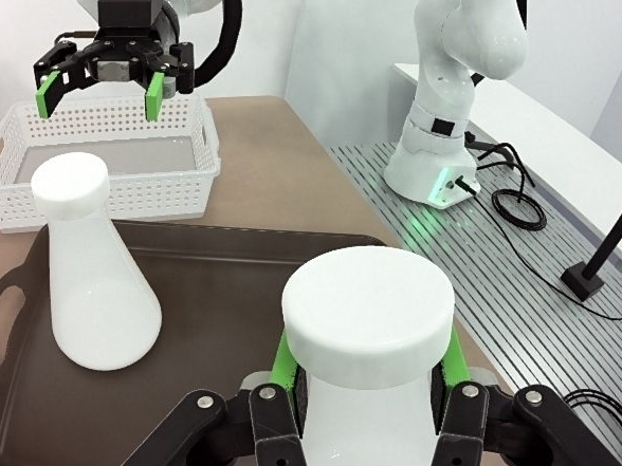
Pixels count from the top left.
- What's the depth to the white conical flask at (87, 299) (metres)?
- 0.279 metres.
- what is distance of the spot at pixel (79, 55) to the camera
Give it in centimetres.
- 31.3 centimetres.
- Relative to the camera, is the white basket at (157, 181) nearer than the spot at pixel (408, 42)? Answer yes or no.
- Yes.
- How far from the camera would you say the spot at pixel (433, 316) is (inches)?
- 4.5 inches.
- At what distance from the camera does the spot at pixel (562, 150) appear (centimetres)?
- 119.6 centimetres.
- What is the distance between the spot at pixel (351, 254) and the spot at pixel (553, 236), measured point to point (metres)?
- 0.837 metres.
